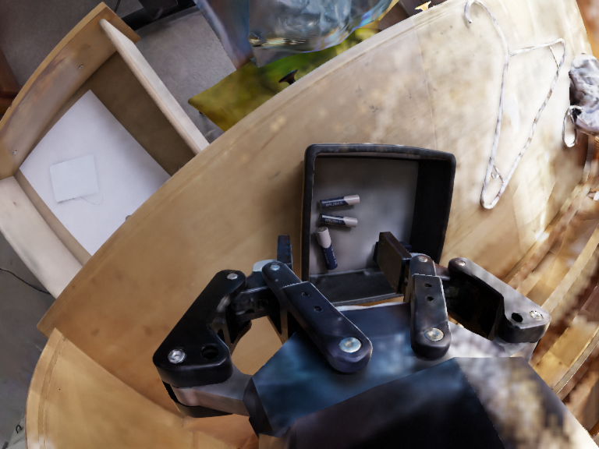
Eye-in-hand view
1. Depth-wise, which is further back, the white paper at column 97, row 218 or the surface at column 206, row 317? Reply in plain English.
Between the surface at column 206, row 317 and the white paper at column 97, row 218, the one that lies farther from the camera is the white paper at column 97, row 218.
2. Let me check the distance from the open desk drawer at column 47, row 247 to the white paper at column 97, row 218. Reply in plain English.
The direct distance between the open desk drawer at column 47, row 247 and the white paper at column 97, row 218 works out to 112 mm.
3. Which of these two is further from the camera: the surface at column 364, row 144, the open desk drawer at column 47, row 247? Reply in plain English.
Depth comparison of the surface at column 364, row 144 and the open desk drawer at column 47, row 247: the farther is the open desk drawer at column 47, row 247.
4. What depth would a depth sensor at the camera report for the surface at column 426, row 228? Reply in plain English.
The surface at column 426, row 228 lies at roughly 322 mm from the camera.
5. Please estimate how far the surface at column 364, row 144 lies from the drawstring bag at column 585, row 111. Reply in plain English.
The direct distance between the surface at column 364, row 144 and the drawstring bag at column 585, row 111 works out to 550 mm.
6. what depth is the drawstring bag at column 585, row 111 at
Reply in plain English.
Measured from the camera, the drawstring bag at column 585, row 111 is 330 mm away.
